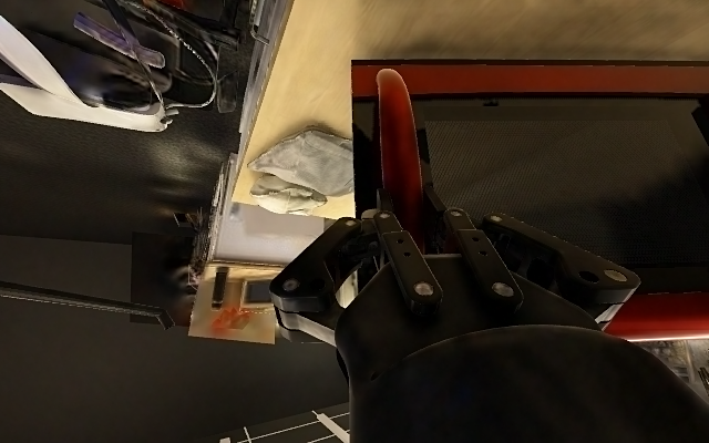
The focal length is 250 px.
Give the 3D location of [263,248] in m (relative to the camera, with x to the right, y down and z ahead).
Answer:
(-0.609, 0.181, 1.634)

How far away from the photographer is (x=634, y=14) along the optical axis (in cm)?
23.7

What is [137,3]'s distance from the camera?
0.957 ft

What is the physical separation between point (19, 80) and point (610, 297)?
60.3 centimetres

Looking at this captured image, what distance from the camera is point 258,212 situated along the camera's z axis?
5.537 ft

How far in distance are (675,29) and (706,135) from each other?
0.383ft

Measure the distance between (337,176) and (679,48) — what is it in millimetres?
441

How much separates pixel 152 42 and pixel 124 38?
92 mm

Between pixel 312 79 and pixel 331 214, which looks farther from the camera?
pixel 331 214

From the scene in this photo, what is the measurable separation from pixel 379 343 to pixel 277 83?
0.325 meters

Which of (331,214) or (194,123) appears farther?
(194,123)

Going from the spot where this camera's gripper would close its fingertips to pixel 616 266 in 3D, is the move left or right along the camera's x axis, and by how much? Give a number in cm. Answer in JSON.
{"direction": "right", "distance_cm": 6.4}

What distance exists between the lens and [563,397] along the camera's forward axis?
3.5 cm

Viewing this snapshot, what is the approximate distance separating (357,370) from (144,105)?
494mm

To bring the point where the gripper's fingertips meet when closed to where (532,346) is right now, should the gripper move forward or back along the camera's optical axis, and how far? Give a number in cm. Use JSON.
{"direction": "back", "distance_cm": 13.3}

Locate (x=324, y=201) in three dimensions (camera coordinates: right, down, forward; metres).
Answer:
(-0.071, -0.048, 0.570)

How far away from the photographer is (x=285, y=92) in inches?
12.37

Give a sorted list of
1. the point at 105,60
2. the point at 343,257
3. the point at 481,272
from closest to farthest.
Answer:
the point at 481,272
the point at 343,257
the point at 105,60

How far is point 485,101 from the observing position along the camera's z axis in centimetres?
23.8

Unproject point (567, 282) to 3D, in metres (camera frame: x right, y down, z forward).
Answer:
(0.078, 0.023, 0.090)

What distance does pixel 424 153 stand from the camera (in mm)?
220

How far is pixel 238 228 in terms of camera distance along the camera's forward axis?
157.8 centimetres

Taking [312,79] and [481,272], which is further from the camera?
[312,79]

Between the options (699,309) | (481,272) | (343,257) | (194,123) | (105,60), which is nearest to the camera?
(481,272)

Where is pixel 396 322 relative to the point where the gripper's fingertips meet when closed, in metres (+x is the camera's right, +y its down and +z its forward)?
(-0.022, 0.047, -0.099)

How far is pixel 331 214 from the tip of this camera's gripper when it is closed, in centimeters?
56.5

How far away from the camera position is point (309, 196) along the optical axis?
20.81 inches
